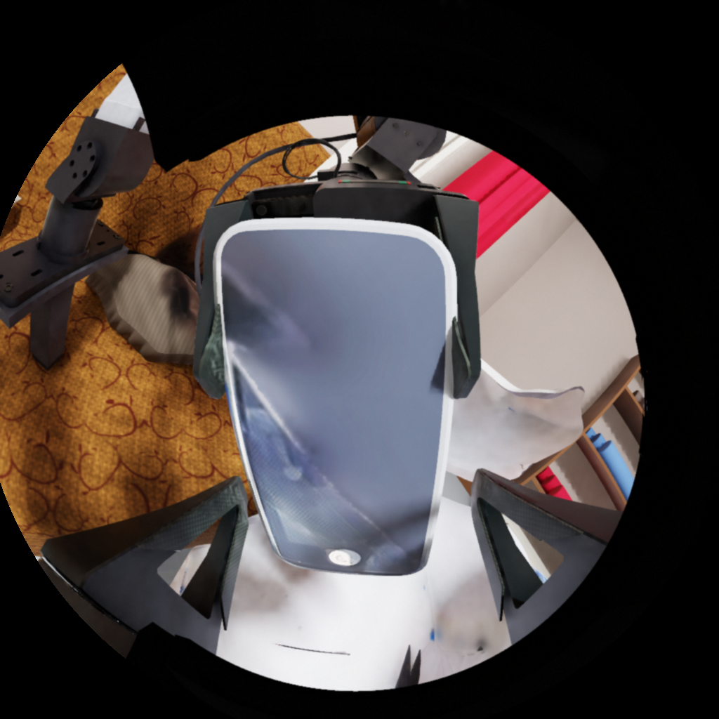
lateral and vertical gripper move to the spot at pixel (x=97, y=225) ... left: 331 mm, up: 193 mm
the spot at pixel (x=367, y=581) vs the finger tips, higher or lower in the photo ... lower
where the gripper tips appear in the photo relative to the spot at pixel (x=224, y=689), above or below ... above
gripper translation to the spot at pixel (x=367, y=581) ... right: 7 mm, down: 117 mm, forward: 18 mm
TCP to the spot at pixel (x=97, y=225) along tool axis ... 155 mm
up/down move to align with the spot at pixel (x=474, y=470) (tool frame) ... down: 190 mm
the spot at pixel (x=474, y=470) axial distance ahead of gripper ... 220 mm
